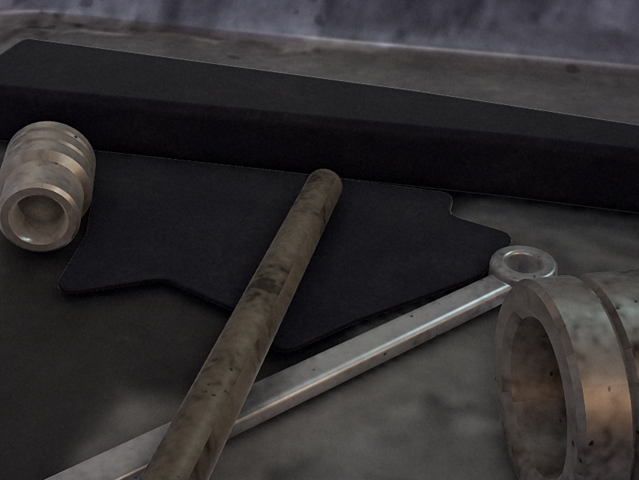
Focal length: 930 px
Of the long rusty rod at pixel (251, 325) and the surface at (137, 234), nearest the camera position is the long rusty rod at pixel (251, 325).
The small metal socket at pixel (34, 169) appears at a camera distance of 17.3 cm.
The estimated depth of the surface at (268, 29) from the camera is 27.5 cm.
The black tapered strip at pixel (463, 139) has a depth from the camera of 19.1 cm.
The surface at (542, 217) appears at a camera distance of 19.2 cm.
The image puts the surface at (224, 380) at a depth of 12.4 cm.
